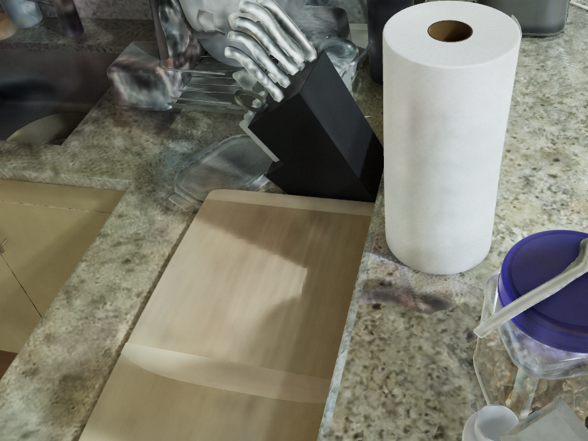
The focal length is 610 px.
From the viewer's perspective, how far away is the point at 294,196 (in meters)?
1.00

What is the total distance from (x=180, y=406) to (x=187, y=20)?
836mm

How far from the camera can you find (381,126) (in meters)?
1.15

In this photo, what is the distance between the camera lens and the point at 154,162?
114.4 centimetres

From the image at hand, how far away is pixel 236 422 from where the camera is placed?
728mm

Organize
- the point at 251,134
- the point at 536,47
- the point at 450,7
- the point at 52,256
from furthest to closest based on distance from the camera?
the point at 52,256, the point at 536,47, the point at 251,134, the point at 450,7

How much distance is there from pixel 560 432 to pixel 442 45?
0.36 meters

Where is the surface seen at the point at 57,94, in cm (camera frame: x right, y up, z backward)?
(-63.2, 33.8, -166.3)

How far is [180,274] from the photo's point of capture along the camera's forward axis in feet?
2.98

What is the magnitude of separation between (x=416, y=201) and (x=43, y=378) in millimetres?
545

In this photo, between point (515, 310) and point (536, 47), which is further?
point (536, 47)

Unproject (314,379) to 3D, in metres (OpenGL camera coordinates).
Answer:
(0.026, -0.195, -0.757)

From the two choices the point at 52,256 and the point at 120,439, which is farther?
the point at 52,256

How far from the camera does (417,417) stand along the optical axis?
0.61 m

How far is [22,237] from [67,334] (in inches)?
23.55

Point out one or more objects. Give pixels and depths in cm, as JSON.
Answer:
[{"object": "knife block", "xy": [314, 104], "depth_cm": 90.0}, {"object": "white paper towel roll", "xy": [441, 54], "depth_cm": 56.0}]

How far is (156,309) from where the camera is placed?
866mm

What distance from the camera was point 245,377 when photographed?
77.0 cm
